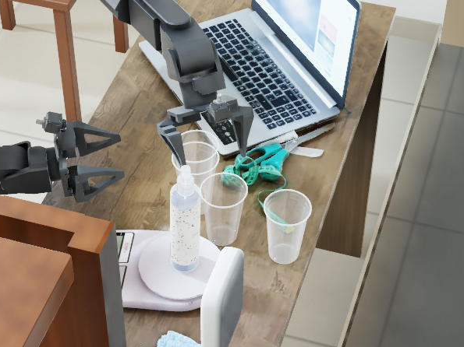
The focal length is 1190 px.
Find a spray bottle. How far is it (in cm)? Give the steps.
Location: (185, 221)
Edge pixels: (170, 227), (199, 227)
Size in pixels = 199 − 170 = 29 px
Real size ≈ 4.6 cm
Depth = focal length × real size ÷ size in pixels = 1190 × 4.6 ÷ 29 = 188.8 cm
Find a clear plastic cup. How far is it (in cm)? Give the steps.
Location: (222, 194)
Edge pixels: (223, 172), (223, 245)
Size in pixels = 245 − 172 = 73 px
Real size ≈ 12.5 cm
Depth = focal length × real size ÷ size in pixels = 1190 × 12.5 ÷ 73 = 203.8 cm
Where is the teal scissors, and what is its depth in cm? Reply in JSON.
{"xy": [280, 156], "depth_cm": 214.1}
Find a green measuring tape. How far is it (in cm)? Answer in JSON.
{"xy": [236, 170], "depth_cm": 210.3}
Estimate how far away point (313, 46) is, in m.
2.249
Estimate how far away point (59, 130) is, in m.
1.895
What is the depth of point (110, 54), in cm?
355.9
